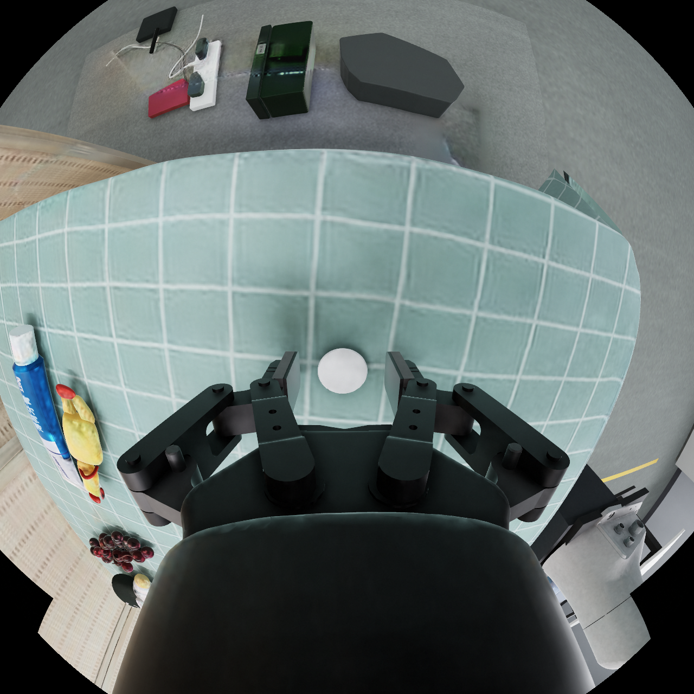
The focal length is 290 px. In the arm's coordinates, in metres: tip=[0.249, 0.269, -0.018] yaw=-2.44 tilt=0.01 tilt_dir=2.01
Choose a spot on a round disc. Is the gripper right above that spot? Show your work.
Round disc: pixel (335, 367)
Spot straight below the gripper: (342, 365)
Gap right in the image: about -0.003 m
Gap up in the image: about -0.001 m
Image right, in the arm's axes = (cos(yaw), sin(yaw)) = (cos(-2.44), sin(-2.44)) = (-0.764, -0.645)
Image up, in the arm's axes = (-sin(yaw), cos(yaw)) = (0.645, -0.764)
Move = gap right * image right + gap up * image up = -0.003 * (-0.764, -0.645) + (-0.001) * (0.645, -0.764) = (0.002, 0.003) m
New position = tip + move = (0.249, 0.269) + (0.002, 0.003) = (0.251, 0.272) m
Length of the move = sqrt(0.002^2 + 0.003^2) = 0.004 m
Lined up (within 0.02 m)? 0.004 < 0.02, so yes
